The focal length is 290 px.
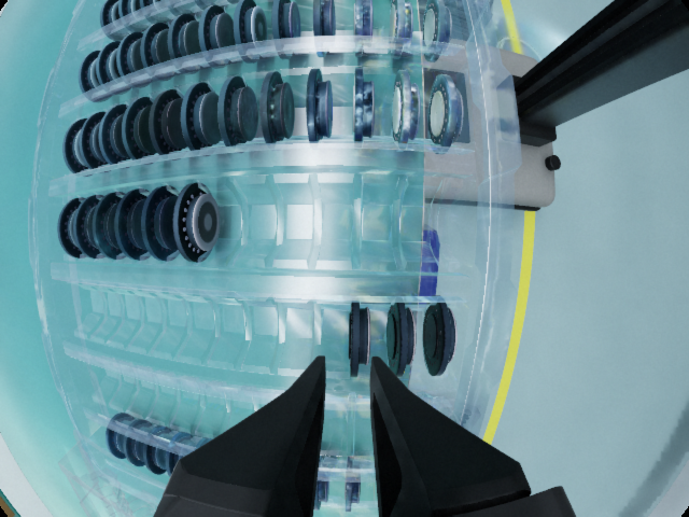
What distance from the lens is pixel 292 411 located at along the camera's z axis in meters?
0.062

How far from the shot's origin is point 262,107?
0.107 m

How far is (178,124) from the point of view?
4.86 inches

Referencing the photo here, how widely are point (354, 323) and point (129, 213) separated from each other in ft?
0.411

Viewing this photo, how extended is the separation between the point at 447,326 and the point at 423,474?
8.5cm

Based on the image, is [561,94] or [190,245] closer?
[190,245]

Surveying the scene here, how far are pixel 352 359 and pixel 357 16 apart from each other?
0.154m

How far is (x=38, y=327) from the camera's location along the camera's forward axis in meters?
0.173

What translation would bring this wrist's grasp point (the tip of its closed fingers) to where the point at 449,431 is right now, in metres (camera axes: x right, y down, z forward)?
(0.021, -0.007, -0.059)

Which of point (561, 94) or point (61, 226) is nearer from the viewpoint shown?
point (61, 226)

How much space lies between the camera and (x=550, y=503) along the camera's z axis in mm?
27

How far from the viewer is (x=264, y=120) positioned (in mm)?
110

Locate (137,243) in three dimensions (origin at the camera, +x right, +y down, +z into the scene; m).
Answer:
(-0.107, -0.008, 0.125)

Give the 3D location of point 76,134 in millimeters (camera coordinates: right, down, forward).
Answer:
(-169, -78, 117)

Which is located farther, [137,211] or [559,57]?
[559,57]

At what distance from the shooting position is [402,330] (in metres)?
0.117

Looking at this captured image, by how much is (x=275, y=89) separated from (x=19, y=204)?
0.303 meters

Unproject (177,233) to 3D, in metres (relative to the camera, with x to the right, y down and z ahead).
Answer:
(-0.074, -0.011, 0.114)

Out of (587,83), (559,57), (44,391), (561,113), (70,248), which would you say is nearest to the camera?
(70,248)

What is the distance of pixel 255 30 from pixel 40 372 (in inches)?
15.29

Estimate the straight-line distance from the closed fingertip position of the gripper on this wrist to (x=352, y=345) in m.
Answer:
0.010

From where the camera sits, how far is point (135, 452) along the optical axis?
0.140m

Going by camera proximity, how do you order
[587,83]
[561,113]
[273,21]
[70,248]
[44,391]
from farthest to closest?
[561,113] → [587,83] → [44,391] → [70,248] → [273,21]

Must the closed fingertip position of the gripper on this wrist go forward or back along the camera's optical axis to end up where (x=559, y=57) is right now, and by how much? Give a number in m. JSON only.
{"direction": "forward", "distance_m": 0.236}

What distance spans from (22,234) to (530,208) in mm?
1051

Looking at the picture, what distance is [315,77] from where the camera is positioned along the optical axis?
10.6 cm

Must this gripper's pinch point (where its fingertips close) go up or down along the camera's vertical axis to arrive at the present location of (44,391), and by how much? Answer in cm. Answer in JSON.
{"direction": "down", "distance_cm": 11.1}
